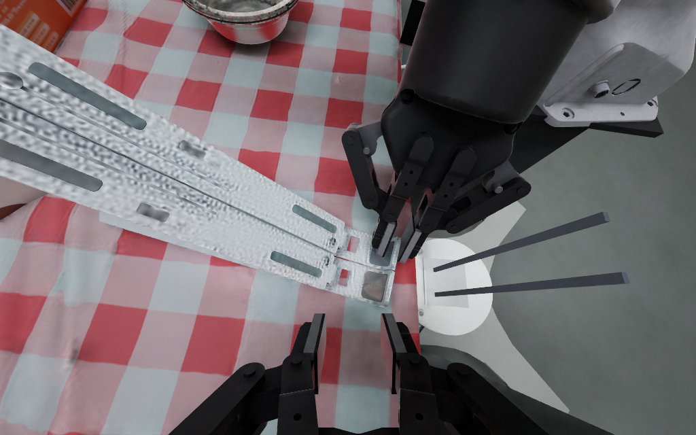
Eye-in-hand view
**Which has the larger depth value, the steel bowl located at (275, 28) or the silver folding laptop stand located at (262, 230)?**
steel bowl

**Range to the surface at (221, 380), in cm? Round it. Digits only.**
19

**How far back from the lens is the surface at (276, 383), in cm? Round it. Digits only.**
10

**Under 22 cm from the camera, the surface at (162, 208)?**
Yes.

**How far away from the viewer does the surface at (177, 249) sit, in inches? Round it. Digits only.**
9

